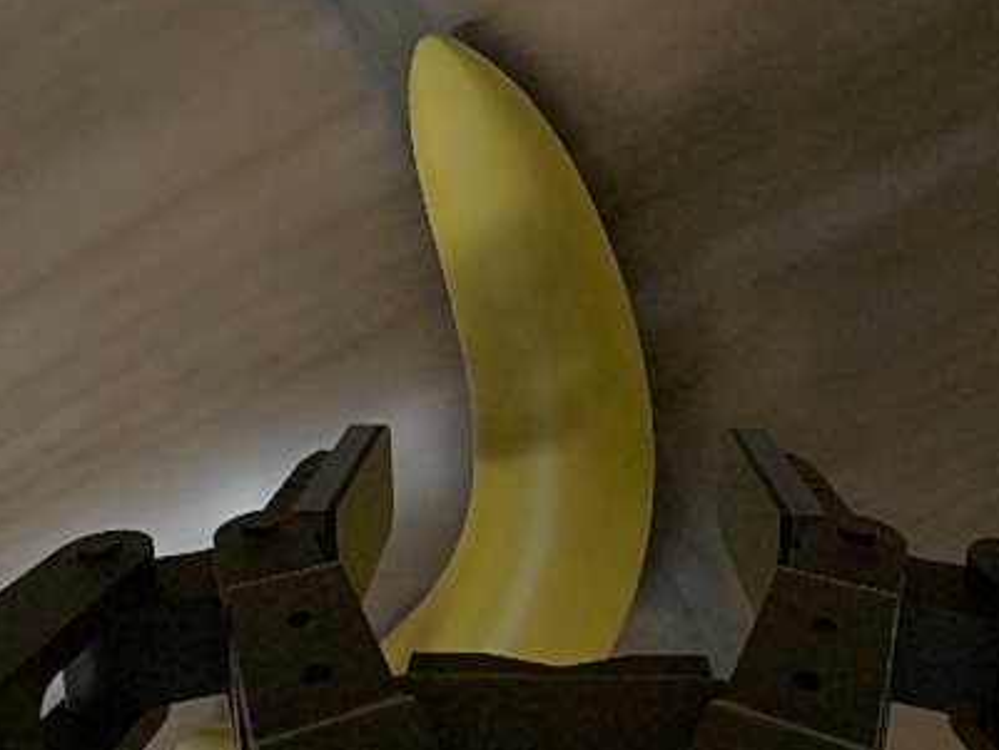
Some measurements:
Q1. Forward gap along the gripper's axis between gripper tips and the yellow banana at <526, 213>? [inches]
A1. 0.3 inches

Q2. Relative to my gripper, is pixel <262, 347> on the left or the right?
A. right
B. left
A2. B. left

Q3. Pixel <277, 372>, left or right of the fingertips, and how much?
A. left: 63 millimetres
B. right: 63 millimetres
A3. A. left: 63 millimetres

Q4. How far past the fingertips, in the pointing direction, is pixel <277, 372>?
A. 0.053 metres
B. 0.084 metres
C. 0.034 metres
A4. C. 0.034 metres

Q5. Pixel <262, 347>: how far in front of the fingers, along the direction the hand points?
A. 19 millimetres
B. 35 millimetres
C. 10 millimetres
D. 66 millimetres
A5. B. 35 millimetres

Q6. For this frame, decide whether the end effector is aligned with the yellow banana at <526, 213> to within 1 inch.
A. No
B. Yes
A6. A. No

